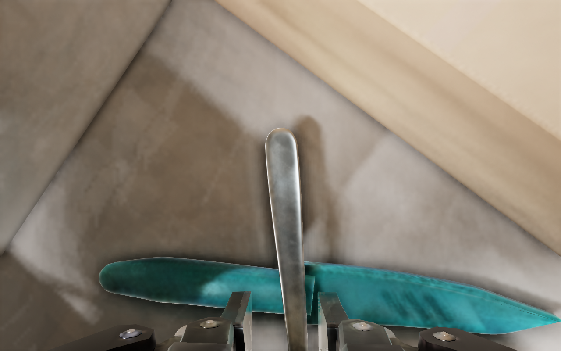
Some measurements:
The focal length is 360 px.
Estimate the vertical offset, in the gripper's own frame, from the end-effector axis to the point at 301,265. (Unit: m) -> 0.018 metres up
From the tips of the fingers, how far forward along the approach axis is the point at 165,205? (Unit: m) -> around 0.030 metres
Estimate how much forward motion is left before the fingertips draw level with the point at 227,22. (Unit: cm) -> around 1.9 centimetres
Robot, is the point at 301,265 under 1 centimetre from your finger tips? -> no
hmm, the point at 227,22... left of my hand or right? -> left
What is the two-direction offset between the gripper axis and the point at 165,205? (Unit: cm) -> 5.5 centimetres left and 4.2 centimetres up
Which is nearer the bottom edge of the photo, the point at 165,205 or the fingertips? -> the fingertips
